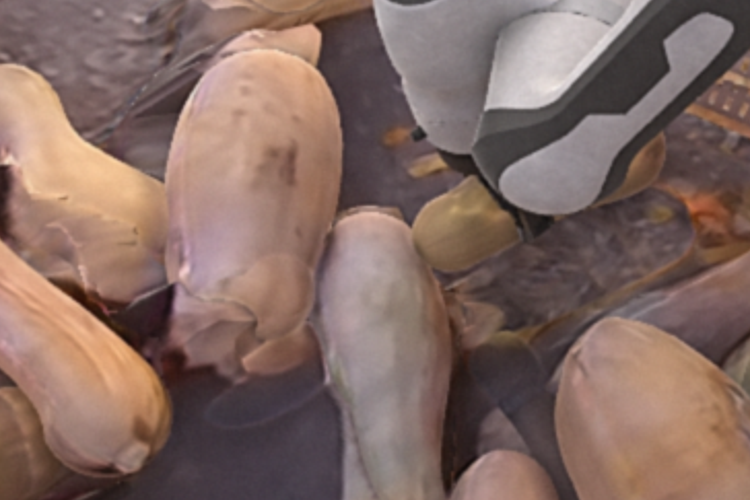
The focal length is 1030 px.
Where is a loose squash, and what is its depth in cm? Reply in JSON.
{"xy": [56, 352], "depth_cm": 81.9}
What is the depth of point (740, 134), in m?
1.030
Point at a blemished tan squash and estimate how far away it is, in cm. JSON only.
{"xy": [656, 478], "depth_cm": 72.2}
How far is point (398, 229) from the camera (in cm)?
93.7
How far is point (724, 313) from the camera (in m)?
0.914
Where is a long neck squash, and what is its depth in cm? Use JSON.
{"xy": [361, 264], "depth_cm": 90.3}
